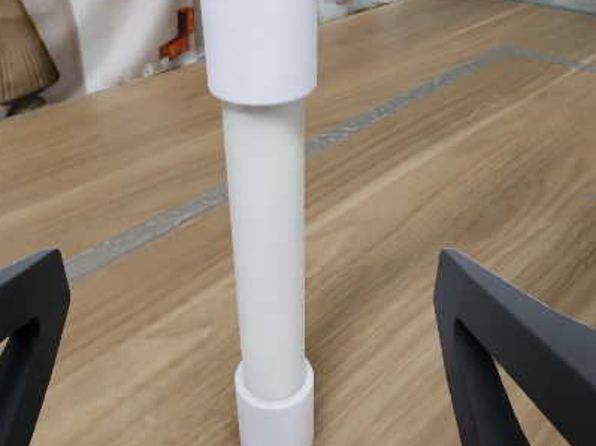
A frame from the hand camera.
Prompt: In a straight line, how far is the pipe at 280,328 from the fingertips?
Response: 9.8 centimeters.

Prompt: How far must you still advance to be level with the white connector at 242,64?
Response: 5.6 centimeters.

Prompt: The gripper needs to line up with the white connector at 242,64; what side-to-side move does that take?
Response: Left by 0.5 centimeters.

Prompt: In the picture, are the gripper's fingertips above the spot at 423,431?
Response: Yes.

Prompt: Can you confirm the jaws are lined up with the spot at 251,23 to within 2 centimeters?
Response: No.

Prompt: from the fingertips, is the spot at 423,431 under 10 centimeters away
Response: No.

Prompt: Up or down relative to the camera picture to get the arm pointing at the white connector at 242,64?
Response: Up.

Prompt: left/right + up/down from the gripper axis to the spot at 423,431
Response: Right by 7.0 centimeters / down by 15.7 centimeters.

